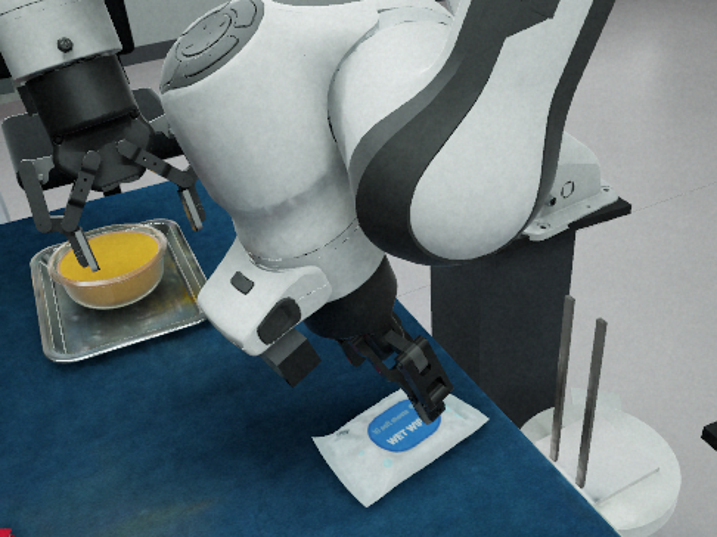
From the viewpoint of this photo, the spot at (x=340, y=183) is 44.0 cm away.
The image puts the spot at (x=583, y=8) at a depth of 30.8 cm.
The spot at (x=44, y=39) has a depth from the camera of 55.3 cm.
